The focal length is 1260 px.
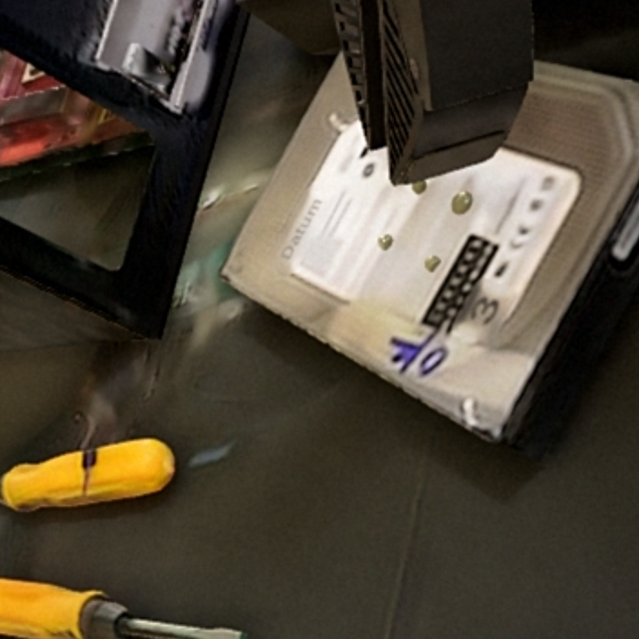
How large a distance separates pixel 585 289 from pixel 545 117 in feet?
0.17

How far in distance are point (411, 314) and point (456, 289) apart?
0.052 feet

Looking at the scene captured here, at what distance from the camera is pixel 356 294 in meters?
0.37

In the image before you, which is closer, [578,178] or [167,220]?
[578,178]

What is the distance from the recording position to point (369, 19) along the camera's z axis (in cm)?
30.6

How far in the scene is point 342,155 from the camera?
1.312 feet

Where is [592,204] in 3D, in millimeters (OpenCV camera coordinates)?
(68, -29, 321)

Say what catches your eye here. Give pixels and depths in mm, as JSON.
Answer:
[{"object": "yellow screwdriver", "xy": [17, 609], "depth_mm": 445}, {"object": "silver hard drive", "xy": [569, 149], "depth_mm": 333}]

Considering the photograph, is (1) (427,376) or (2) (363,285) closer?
(1) (427,376)

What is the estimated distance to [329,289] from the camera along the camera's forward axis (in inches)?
14.97

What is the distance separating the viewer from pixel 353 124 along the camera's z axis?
0.40 metres

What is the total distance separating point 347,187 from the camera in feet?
1.29

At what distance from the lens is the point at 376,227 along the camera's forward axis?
0.38 meters

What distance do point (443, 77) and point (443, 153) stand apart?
0.110ft

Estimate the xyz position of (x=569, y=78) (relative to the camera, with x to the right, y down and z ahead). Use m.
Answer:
(0.067, -0.065, 0.342)

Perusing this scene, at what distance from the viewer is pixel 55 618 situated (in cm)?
43.0

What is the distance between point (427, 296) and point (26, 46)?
19.1 centimetres

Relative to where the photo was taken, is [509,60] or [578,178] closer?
[509,60]
